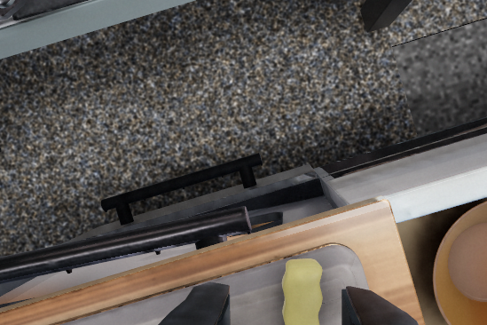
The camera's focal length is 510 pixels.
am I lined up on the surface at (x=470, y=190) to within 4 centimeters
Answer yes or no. No
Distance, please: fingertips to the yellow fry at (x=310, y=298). 2.2 centimeters
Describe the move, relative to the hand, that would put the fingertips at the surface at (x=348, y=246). Right: 2.7 centimeters, up: 1.5 centimeters, forward: 4.4 centimeters
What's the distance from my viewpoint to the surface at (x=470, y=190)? 22.1 centimeters
